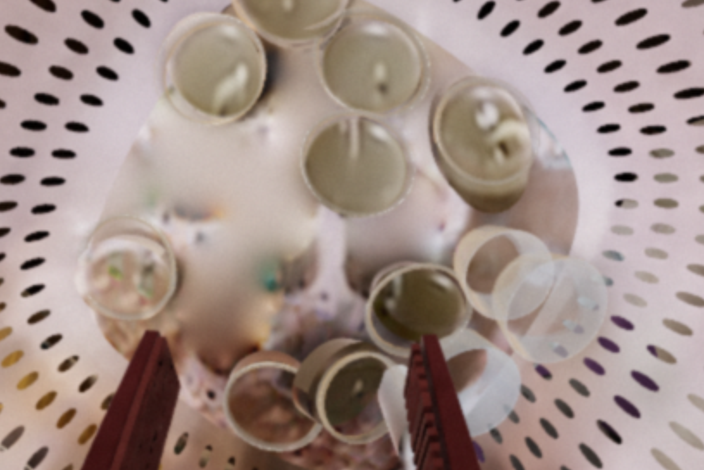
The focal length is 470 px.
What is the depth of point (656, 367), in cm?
15.4
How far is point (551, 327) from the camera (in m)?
0.205
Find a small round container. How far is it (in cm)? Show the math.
Location: (351, 184)
Endpoints: (315, 121), (399, 205)
Size in pixels = sqrt((399 - 315)^2 + (205 - 121)^2) = 119 px
Actual size ≈ 4.5 cm
Distance = focal length * actual size / size in pixels = 470 * 4.5 / 119 = 17.8 cm
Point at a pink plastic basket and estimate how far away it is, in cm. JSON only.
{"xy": [223, 209], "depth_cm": 19.2}
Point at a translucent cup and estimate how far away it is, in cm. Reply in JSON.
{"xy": [497, 375], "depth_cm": 19.6}
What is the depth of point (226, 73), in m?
0.168
